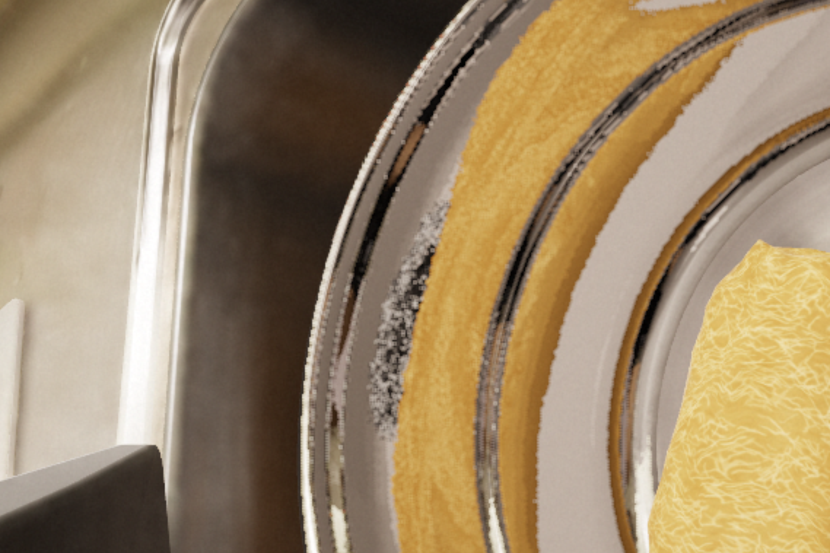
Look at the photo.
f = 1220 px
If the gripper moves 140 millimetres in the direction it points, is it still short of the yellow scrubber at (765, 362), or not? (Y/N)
Y
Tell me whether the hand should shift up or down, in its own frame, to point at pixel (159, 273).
Down
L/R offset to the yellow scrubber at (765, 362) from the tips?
Right 96 millimetres
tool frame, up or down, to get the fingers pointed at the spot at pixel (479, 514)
Down
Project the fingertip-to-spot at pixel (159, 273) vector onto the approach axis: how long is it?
About 357 millimetres
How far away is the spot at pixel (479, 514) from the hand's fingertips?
About 389 millimetres
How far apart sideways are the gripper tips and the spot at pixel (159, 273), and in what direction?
Left 124 millimetres
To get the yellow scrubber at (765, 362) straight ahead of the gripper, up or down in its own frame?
Down
